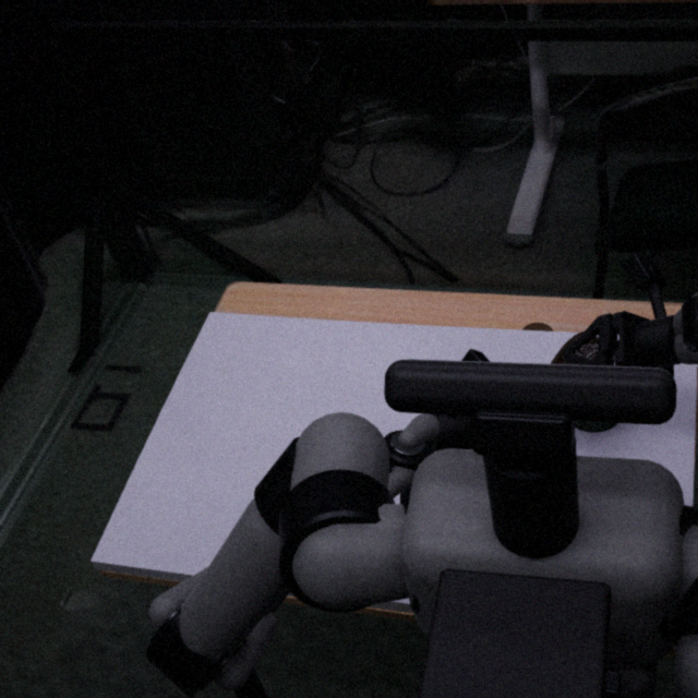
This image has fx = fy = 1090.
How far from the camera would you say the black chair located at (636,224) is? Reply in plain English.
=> 212 cm or so.
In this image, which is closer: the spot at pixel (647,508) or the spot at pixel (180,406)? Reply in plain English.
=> The spot at pixel (647,508) is closer.
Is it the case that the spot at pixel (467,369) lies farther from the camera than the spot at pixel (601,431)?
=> No.
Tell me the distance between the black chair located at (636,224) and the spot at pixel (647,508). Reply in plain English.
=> Straight line: 146 cm.
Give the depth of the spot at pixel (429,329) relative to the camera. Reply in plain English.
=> The depth is 172 cm.
